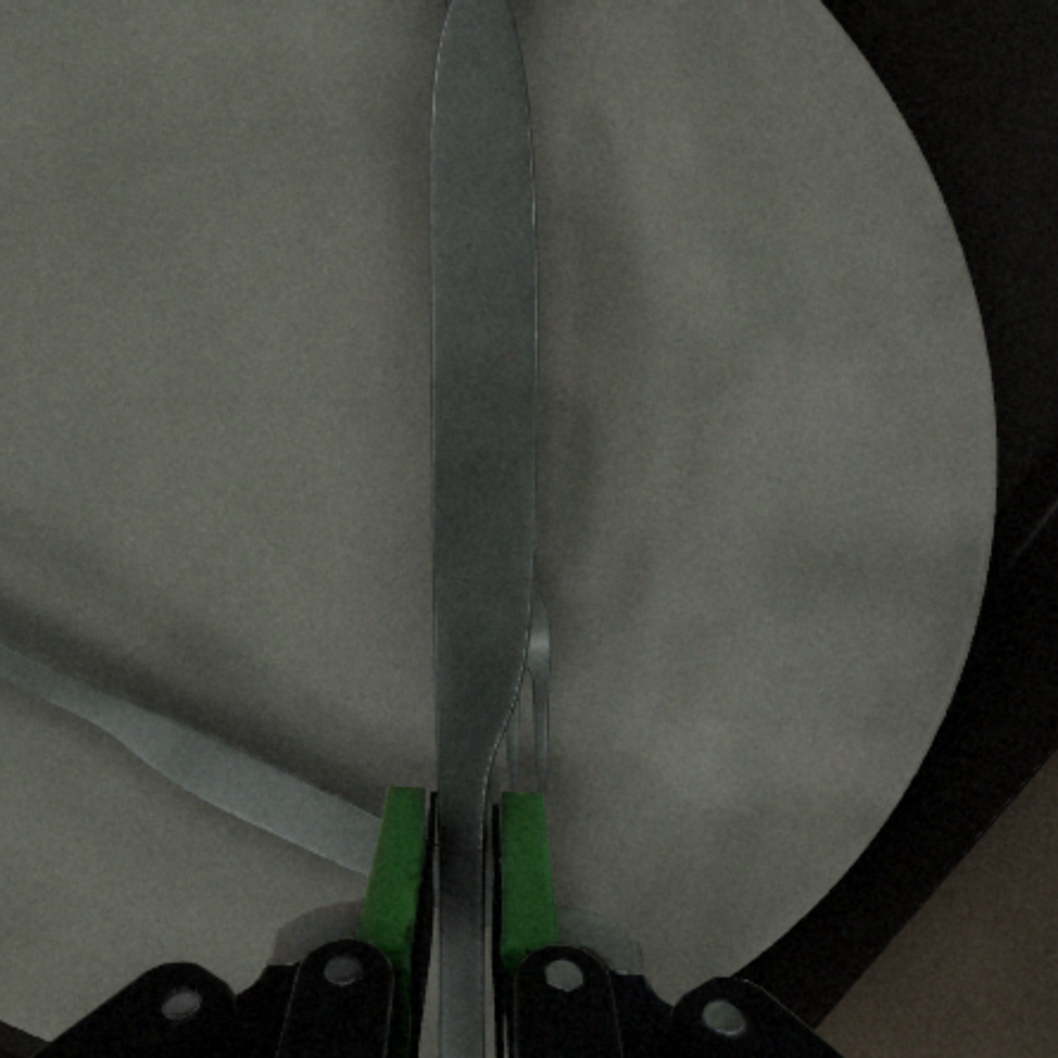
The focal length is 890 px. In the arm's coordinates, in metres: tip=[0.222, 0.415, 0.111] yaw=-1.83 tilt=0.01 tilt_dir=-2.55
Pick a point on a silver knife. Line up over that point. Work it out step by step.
Silver knife: pixel (219, 759)
Going straight down, the gripper lands at: (468, 719)
Offset right in the image ≈ -0.051 m
Offset up in the image ≈ -0.002 m
Image right, in the arm's axes = (cos(yaw), sin(yaw)) = (cos(-1.83), sin(-1.83)) = (-0.256, -0.967)
Image up, in the arm's axes = (-sin(yaw), cos(yaw)) = (0.967, -0.256)
Move = offset right × image right + offset up × image up = -0.051 × (-0.256, -0.967) + (-0.002) × (0.967, -0.256) = (0.011, 0.050) m
Target = tip + move = (0.222, 0.415) + (0.011, 0.050) = (0.233, 0.465) m
Length of the move = √(0.011² + 0.050²) = 0.051 m
Already lined up (within 0.02 m)? 0.051 ≥ 0.02, so no
